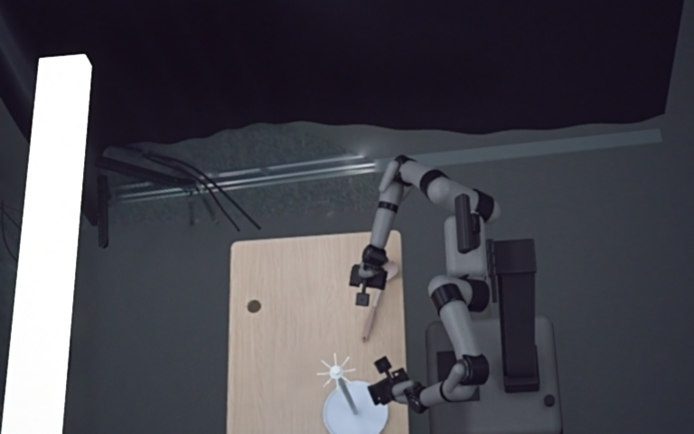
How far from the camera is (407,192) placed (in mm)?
4160

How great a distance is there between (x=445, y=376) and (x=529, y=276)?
1.03 metres

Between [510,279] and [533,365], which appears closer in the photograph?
[510,279]

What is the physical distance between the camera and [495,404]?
190.01 inches

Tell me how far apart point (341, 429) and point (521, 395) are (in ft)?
2.79

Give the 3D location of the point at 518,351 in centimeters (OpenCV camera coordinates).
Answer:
(58.7, 46.0, 453.0)

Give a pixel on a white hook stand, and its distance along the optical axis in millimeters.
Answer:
[358,410], 4310 millimeters

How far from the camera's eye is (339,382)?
400.5cm

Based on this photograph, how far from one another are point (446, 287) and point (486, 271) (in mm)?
181

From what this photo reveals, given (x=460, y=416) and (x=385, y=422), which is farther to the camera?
(x=460, y=416)

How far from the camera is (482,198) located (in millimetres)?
3944

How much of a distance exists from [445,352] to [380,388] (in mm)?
975

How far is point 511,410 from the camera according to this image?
4.81 meters

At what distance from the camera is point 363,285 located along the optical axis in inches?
166.42

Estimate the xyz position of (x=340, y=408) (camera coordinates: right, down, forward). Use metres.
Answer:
(-0.022, 0.625, 4.322)

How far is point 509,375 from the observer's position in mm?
4748

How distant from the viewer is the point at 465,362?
3612 mm

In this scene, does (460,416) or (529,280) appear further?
(460,416)
